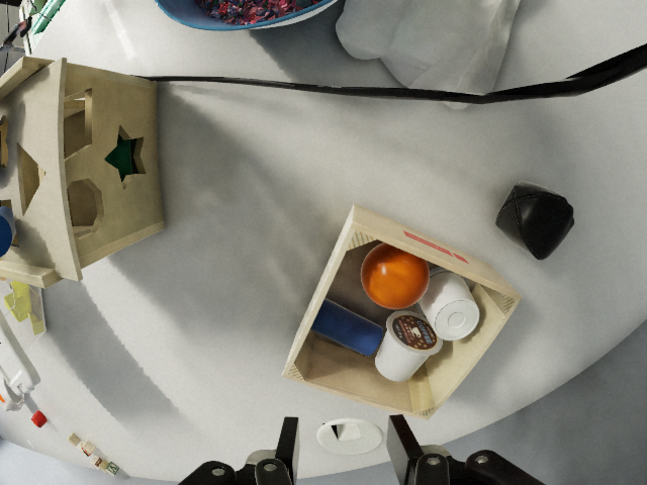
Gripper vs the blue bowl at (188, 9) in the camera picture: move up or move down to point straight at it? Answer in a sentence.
It has to go up to point at the blue bowl at (188, 9).

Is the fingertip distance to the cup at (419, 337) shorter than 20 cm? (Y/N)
Y

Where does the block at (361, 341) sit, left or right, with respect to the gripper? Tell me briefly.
Right for the block at (361, 341).

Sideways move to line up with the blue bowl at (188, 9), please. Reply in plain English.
Roughly 10.9 cm to the left for the blue bowl at (188, 9).

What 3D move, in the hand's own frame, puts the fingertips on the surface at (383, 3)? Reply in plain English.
3.6 cm to the right, 28.2 cm up and 2.8 cm forward from the fingertips.

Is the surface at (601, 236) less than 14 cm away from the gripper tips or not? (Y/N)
N

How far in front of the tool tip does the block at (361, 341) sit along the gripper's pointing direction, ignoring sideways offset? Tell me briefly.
Close to 9.5 cm.

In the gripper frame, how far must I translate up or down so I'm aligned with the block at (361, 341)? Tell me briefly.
2.3 cm up in the tool frame.

